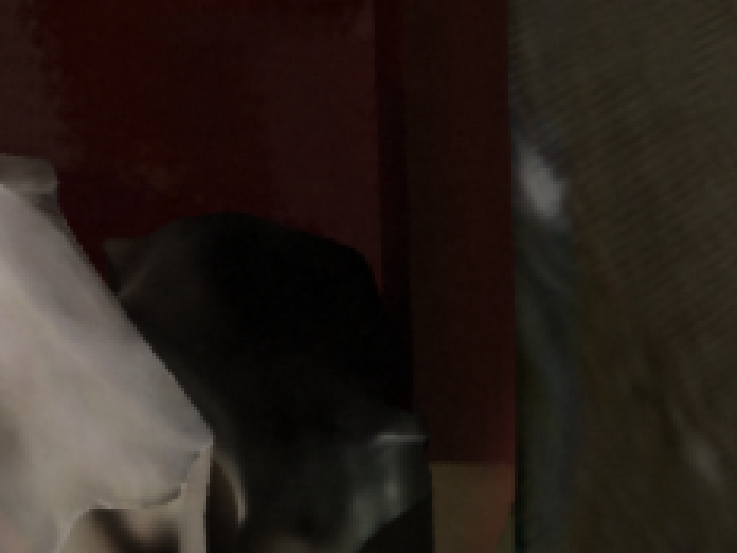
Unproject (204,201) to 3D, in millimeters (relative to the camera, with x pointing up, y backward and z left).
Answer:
(60, -1461, 132)

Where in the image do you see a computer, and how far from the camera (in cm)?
(652,354), 80.0 cm

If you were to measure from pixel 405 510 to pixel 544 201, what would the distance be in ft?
0.565

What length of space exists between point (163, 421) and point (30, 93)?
63.7 centimetres

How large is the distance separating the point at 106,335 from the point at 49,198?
9.2 cm

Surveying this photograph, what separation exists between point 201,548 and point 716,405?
27.6cm

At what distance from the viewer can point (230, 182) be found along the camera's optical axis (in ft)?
4.765

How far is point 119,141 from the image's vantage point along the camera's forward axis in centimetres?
146.5

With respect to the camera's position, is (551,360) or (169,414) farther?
(169,414)

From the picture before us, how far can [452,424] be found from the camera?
1063mm

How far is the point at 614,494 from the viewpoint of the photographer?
0.818 meters

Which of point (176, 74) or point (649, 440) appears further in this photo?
point (176, 74)

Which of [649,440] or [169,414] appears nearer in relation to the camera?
[649,440]

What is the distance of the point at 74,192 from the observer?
1483mm

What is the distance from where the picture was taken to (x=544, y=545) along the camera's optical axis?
32.65 inches

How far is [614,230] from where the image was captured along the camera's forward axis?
0.789m

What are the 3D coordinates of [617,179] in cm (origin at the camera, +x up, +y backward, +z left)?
(4.3, -78.3, -11.0)

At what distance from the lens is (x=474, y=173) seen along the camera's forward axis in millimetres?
1148
